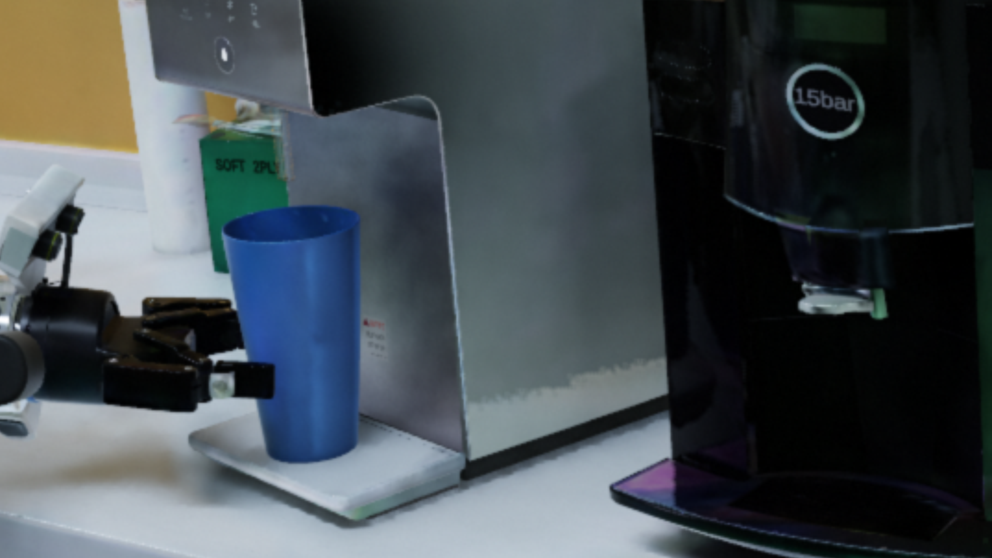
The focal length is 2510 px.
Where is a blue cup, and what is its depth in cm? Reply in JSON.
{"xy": [289, 272], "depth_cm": 152.7}
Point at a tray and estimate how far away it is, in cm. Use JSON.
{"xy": [442, 472], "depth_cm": 156.2}
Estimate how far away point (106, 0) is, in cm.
228.2
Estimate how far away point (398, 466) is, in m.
1.559
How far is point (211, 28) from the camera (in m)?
1.506
